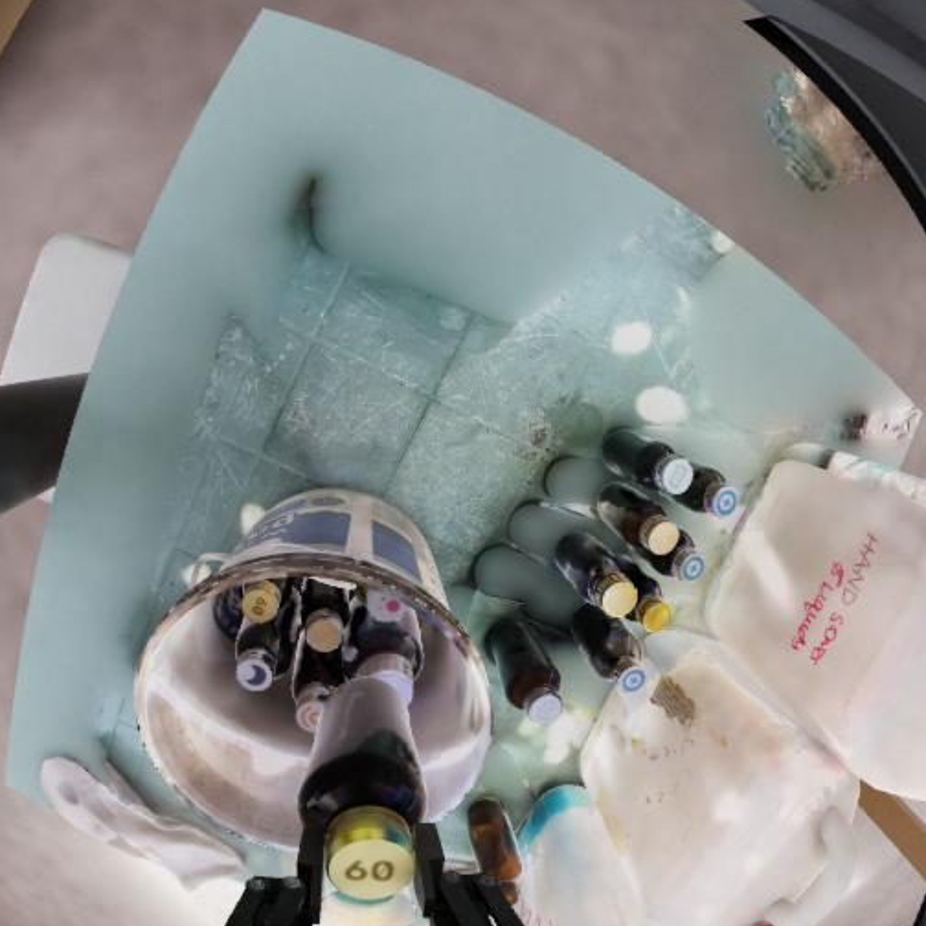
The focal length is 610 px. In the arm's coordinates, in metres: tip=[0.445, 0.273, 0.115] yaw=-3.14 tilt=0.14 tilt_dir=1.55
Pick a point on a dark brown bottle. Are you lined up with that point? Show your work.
Dark brown bottle: pixel (524, 658)
Going straight down, the gripper lands at: (365, 683)
Gap right in the picture ≈ 0.140 m
Gap up in the picture ≈ -0.092 m, ignoring height (the point only appears above the landing spot because of the viewpoint)
Picture right, in the arm's axes = (cos(yaw), sin(yaw)) = (cos(-3.14), sin(-3.14)) = (-1.000, -0.002)
Picture up, in the arm's axes = (-sin(yaw), cos(yaw)) = (0.002, -1.000)
Move = gap right × picture right + gap up × picture up = 0.140 × (-1.000, -0.002) + (-0.092) × (0.002, -1.000) = (-0.140, 0.092) m
New position = tip + move = (0.445, 0.273) + (-0.140, 0.092) = (0.305, 0.365) m
Length of the move = √((-0.140)² + 0.092²) = 0.168 m
Lined up (within 0.02 m)? 0.168 ≥ 0.02, so no
